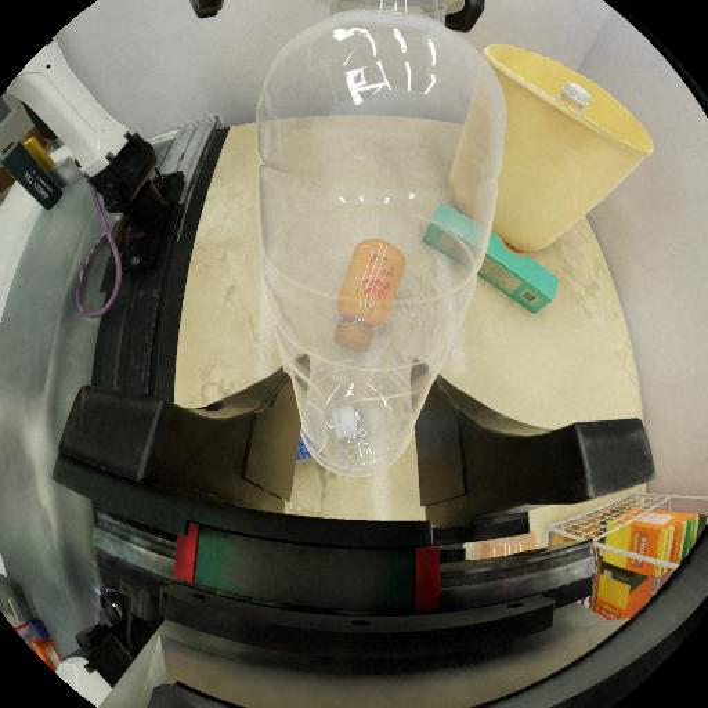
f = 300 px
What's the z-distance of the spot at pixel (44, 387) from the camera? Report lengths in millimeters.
301
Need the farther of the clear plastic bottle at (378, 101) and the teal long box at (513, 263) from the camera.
teal long box
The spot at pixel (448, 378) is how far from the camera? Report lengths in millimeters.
339
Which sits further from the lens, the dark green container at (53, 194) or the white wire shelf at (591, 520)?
dark green container
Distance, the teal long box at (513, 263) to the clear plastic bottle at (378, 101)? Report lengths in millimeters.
362
